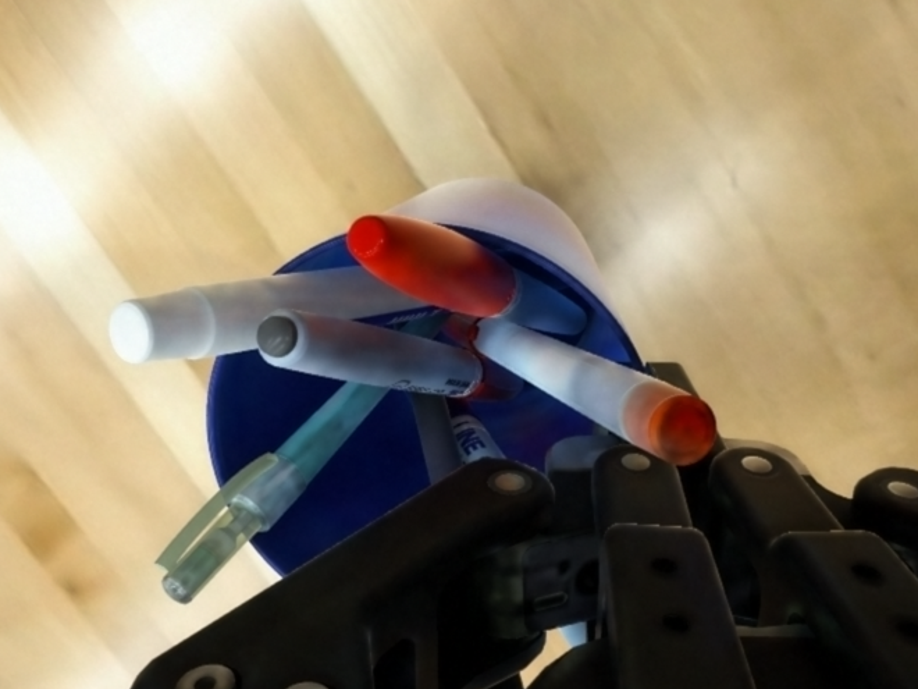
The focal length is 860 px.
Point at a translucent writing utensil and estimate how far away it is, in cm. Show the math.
Position in the image: (255, 487)
Edges: (249, 463), (290, 504)
Apparent size = sqrt((290 - 249)^2 + (504 - 463)^2) = 58 px
Actual size ≈ 1.1 cm
Depth = focal length * actual size / apparent size = 860 * 1.1 / 58 = 16.3 cm
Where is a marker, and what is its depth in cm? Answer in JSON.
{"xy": [416, 357], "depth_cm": 15.1}
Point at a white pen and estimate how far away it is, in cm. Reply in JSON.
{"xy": [601, 390], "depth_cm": 10.7}
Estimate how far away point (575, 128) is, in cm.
25.6
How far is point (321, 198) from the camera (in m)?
0.273
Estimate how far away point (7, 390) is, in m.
0.310
